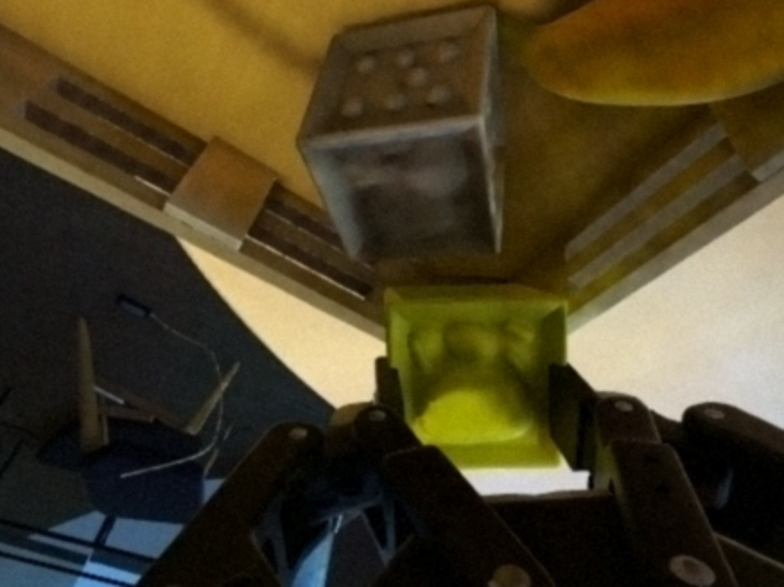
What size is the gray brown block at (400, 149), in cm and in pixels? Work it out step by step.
Real size ≈ 7.5 cm
Edge pixels: (391, 23), (409, 258)
Size in the image = √((409 − 391)² + (258 − 23)²) = 236 px
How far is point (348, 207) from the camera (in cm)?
17.0
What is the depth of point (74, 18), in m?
0.192
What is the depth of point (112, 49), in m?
0.198
